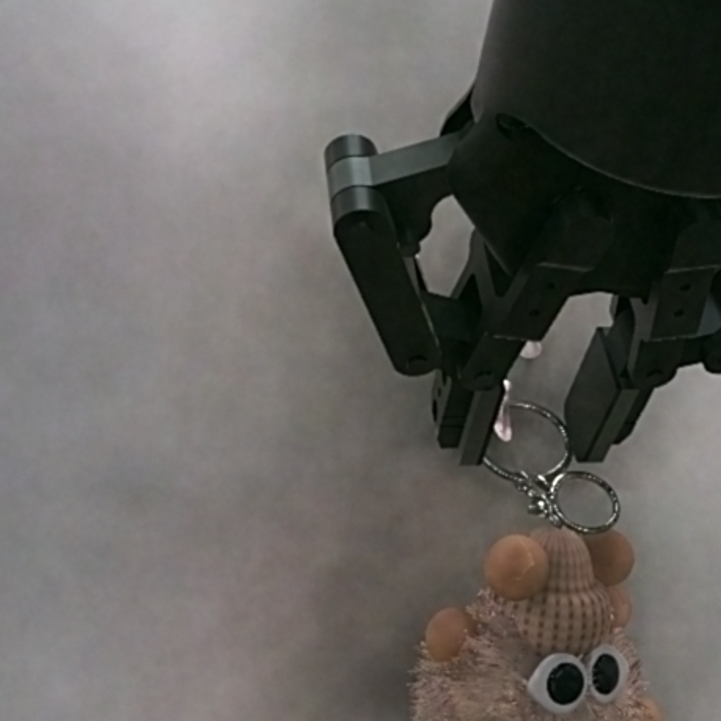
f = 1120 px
- closer one (the spot at pixel 501,250, the plush keychain at 544,663): the spot at pixel 501,250
- straight-line distance the spot at pixel 396,663 to the plush keychain at 544,663: 0.072 m
- the spot at pixel 396,663 depth estimate: 0.346 m
- estimated depth of the spot at pixel 629,35: 0.182 m
- the spot at pixel 668,665 camera depth: 0.363 m
- the spot at pixel 140,534 depth value: 0.326 m
